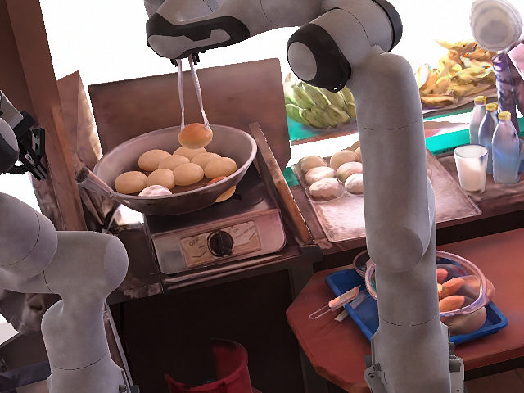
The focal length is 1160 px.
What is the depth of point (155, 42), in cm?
215.9
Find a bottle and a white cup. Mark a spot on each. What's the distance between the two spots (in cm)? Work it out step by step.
Bottle: pixel (501, 159), depth ≈ 275.4 cm
White cup: pixel (474, 160), depth ≈ 270.6 cm
Offset in the image plane ≈ 7.3 cm
Depth offset = 275.4 - 270.6 = 4.8 cm
Distance = sqrt(offset in the image plane^2 + depth offset^2) = sqrt(7.3^2 + 4.8^2) = 8.7 cm
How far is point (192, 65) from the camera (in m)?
2.461
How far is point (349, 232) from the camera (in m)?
2.626
